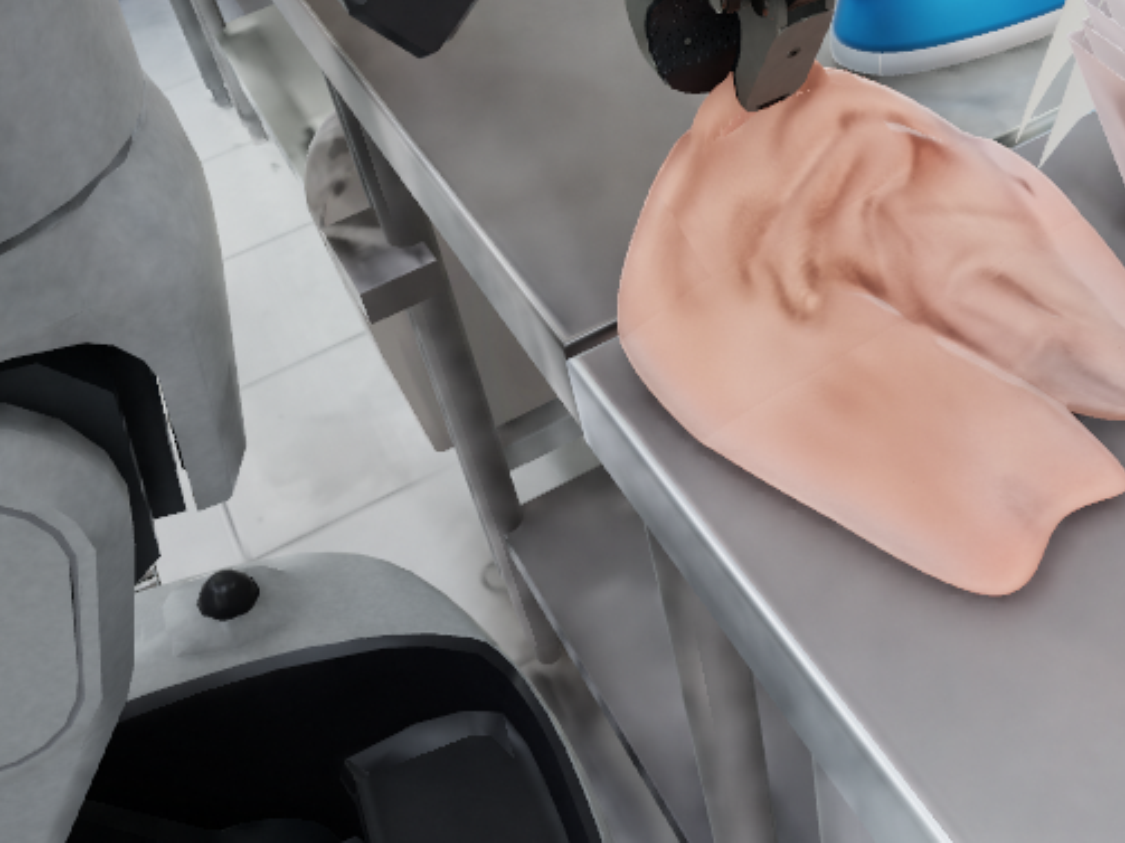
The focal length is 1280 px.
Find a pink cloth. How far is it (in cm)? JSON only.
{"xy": [947, 289], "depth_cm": 38.3}
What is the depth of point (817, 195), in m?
0.399
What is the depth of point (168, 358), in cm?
50.2
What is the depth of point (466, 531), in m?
1.506
